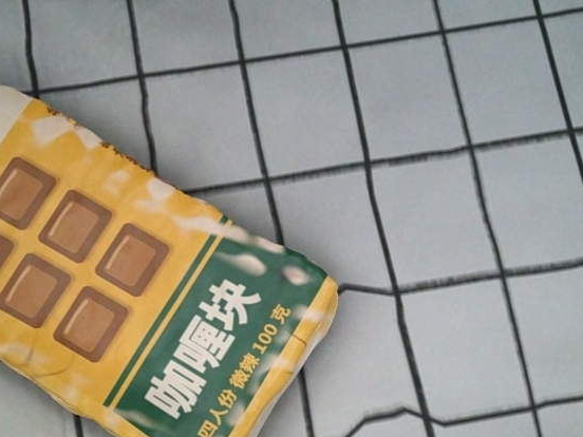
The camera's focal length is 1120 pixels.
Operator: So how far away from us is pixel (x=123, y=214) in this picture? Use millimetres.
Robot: 372
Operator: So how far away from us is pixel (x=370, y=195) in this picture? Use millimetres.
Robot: 400
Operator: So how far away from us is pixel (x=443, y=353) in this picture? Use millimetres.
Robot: 384
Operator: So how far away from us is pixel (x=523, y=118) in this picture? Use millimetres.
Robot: 411
